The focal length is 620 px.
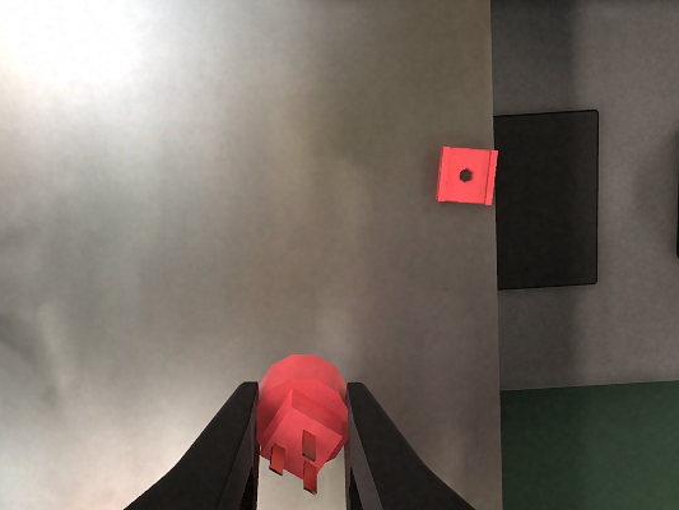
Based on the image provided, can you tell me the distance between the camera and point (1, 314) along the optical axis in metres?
0.164

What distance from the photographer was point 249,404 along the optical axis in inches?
3.91

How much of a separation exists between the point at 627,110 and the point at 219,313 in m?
0.669

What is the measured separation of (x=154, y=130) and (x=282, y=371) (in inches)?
3.06

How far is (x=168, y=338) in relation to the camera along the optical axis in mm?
166

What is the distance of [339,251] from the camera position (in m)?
0.163

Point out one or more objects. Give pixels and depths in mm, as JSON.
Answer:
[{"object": "red electrical connector", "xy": [287, 402], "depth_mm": 105}, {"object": "small red clip", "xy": [466, 157], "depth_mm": 158}]

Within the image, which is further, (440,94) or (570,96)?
(570,96)

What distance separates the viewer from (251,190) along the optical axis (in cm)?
16.0

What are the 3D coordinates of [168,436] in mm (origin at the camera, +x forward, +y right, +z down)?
(170, -47, 50)

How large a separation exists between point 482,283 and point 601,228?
2.037 ft

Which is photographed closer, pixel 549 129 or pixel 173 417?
pixel 173 417

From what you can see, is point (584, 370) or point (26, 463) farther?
point (584, 370)

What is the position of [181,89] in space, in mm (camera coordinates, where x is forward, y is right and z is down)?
(156, -40, -41)

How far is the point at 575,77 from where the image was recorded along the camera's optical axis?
697mm

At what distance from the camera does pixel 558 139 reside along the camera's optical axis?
701 millimetres

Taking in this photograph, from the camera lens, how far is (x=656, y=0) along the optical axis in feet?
2.262

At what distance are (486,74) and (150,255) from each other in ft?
0.320
